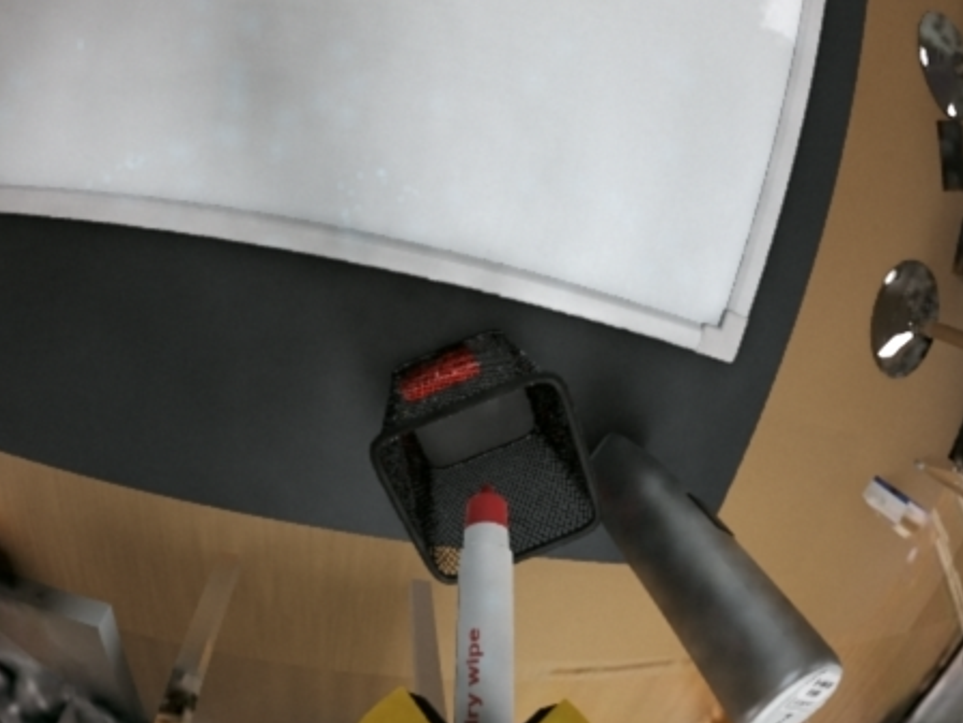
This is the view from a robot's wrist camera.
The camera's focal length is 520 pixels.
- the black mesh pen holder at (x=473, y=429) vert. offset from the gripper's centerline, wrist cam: up by 6 centimeters
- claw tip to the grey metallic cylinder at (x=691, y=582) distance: 12 centimeters
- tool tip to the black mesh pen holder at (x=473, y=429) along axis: 19 centimeters
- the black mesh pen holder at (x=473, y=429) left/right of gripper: left
